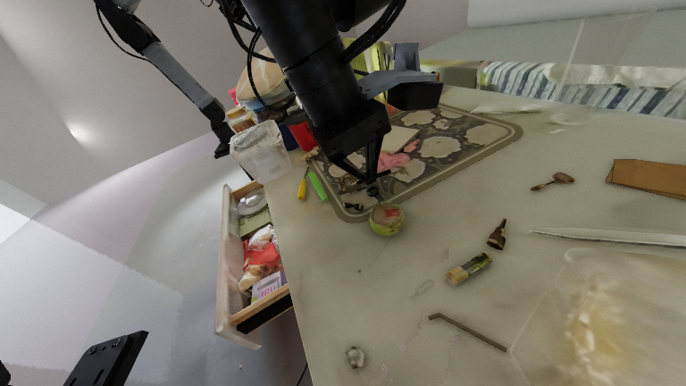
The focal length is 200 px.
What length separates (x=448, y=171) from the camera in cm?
36.4

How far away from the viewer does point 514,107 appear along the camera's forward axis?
441 mm

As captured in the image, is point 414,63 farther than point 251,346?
No

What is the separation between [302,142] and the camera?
1.825ft

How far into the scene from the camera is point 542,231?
0.245 metres

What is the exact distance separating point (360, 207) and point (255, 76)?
0.464m

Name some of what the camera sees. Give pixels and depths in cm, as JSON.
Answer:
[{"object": "clear cup", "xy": [604, 41], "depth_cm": 28.3}, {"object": "thin bent brown rod", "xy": [474, 334], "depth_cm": 19.5}, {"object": "round clear lid", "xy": [251, 205], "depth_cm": 76.2}, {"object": "open drawer", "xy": [239, 317], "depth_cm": 43.0}]

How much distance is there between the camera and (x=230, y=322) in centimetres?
42.7

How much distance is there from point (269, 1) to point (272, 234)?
606mm

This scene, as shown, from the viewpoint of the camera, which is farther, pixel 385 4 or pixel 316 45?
pixel 385 4

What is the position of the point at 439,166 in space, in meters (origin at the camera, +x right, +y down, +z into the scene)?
(0.179, -0.049, 0.380)

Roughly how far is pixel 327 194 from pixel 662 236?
414 mm

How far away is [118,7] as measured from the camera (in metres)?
0.526

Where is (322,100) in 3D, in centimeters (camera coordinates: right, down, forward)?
(-1.7, -7.9, 17.4)

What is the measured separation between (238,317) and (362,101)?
48.6 cm

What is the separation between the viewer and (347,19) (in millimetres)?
171

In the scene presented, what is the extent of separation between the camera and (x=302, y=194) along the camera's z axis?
0.416 meters

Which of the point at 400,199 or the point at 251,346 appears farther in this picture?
the point at 251,346
